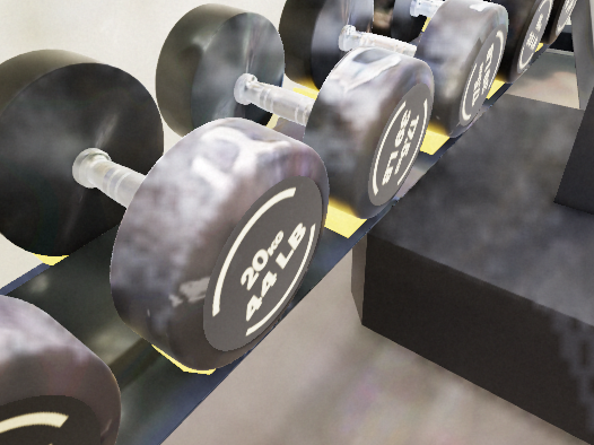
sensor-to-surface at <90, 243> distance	19.9 inches
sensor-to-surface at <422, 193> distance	32.1 inches
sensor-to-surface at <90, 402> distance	10.8 inches
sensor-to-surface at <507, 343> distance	27.0 inches
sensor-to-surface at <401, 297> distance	30.3 inches
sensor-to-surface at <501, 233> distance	28.7 inches
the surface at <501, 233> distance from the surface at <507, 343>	6.2 inches
